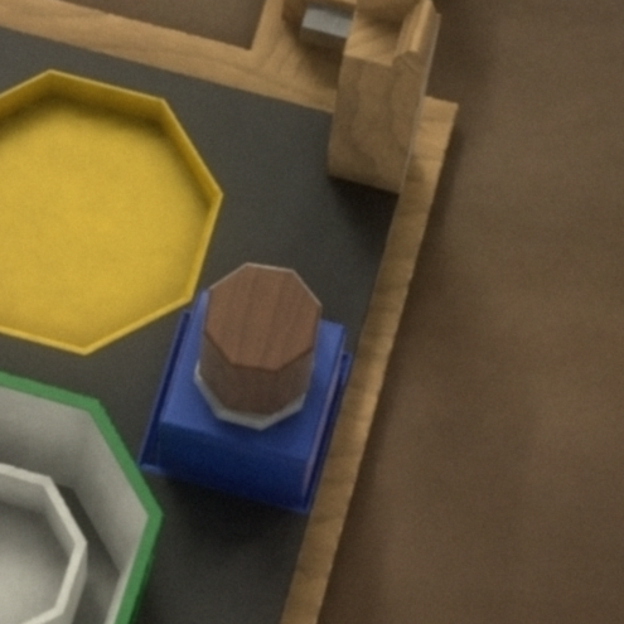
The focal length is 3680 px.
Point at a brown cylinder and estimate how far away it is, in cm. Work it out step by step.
Position in the image: (254, 344)
Endpoints: (201, 330), (315, 348)
Size in pixels = √((315 − 201)² + (348 − 330)²) = 115 px
Physical size ≈ 2.0 cm
Distance = focal length × physical size ÷ size in pixels = 3680 × 2.0 ÷ 115 = 64.0 cm
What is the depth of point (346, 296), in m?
0.694
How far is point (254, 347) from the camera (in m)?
0.639
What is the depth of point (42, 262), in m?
0.703
